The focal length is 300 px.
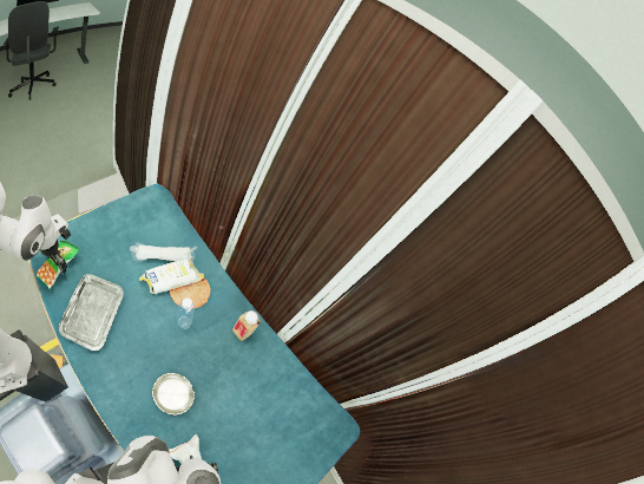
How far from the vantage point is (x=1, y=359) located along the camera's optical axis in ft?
1.351

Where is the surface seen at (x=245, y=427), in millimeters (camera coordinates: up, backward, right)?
(-605, -816, -251)

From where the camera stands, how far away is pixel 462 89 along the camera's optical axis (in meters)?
0.448

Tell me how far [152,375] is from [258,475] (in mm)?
472

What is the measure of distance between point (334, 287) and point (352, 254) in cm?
11.9

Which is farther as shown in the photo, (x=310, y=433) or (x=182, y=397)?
(x=310, y=433)

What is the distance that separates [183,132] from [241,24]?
479mm

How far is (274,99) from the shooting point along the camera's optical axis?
831mm

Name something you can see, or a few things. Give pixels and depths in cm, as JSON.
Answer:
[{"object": "orange woven round coaster", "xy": [202, 290], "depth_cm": 103.3}, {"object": "silver metal tray", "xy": [105, 294], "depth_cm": 83.9}, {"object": "plate", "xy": [181, 392], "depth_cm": 79.0}]

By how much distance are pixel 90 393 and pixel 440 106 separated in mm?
1195

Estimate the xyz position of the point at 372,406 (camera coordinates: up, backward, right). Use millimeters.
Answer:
(-758, -1210, 233)

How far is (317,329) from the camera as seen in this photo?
1.006 meters

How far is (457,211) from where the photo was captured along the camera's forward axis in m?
0.537

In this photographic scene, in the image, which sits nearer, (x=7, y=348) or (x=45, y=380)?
(x=7, y=348)

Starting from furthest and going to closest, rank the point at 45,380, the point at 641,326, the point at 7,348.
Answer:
the point at 45,380, the point at 7,348, the point at 641,326

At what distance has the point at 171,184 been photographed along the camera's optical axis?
119.6cm

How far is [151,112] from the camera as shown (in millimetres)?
980

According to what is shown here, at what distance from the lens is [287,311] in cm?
105.7
